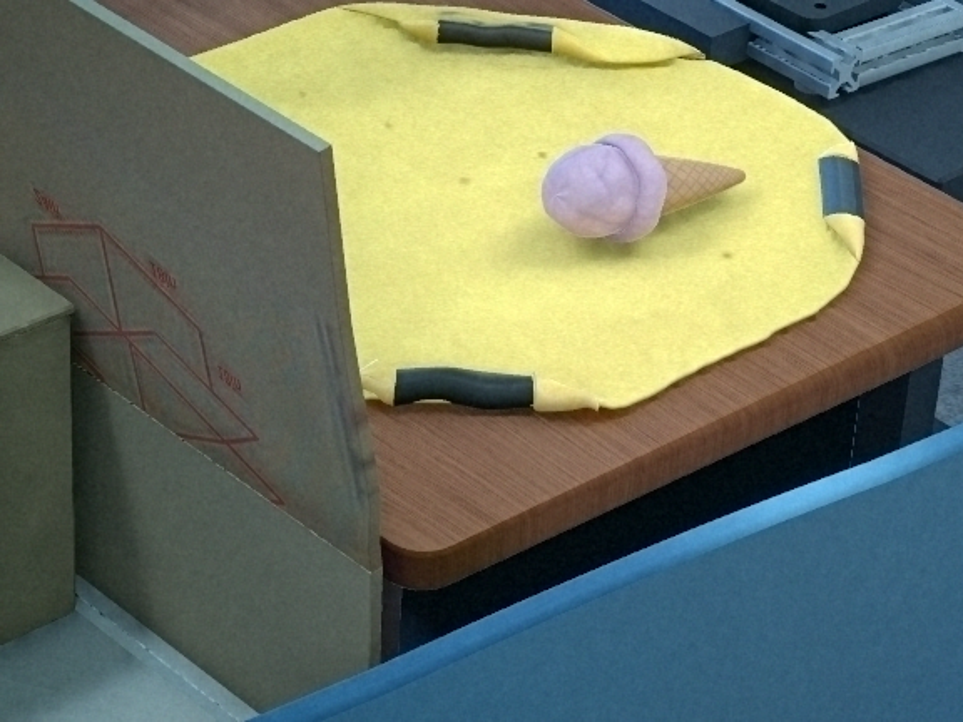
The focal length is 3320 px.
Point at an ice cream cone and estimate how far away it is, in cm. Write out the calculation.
Pixel: (601, 198)
Edge pixels: (613, 133), (658, 217)
Size in the image = √((658 - 613)² + (217 - 133)²) = 95 px
Physical size ≈ 3.7 cm
Distance from the camera = focal length · physical size / size in the image = 3320 · 3.7 / 95 = 129.3 cm
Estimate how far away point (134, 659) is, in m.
1.217
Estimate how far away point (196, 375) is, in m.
1.121
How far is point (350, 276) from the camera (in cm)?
123.6
